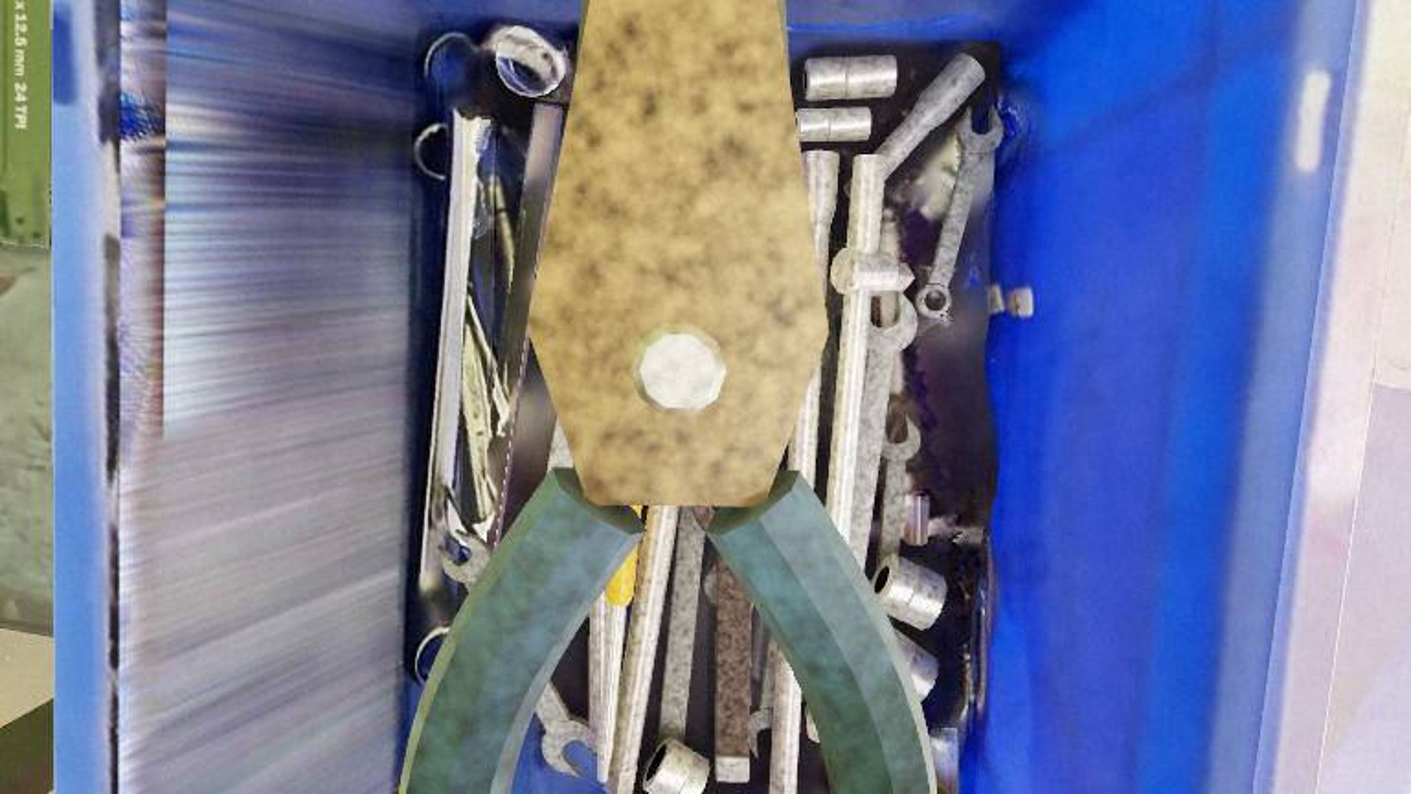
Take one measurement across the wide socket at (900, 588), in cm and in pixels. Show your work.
True size ~ 3.1 cm
Endpoints: (874, 576), (942, 607)
Size in pixels = sqrt((942 - 874)**2 + (607 - 576)**2) = 75 px
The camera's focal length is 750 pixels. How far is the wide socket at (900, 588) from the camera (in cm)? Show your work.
Depth = focal length * true size / size in pixels = 750 * 3.1 / 75 = 31.0 cm
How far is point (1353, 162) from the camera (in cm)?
16.7
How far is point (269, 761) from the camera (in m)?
0.245
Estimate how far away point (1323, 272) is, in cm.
16.9
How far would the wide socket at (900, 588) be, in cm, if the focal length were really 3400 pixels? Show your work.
Depth = focal length * true size / size in pixels = 3400 * 3.1 / 75 = 140.5 cm
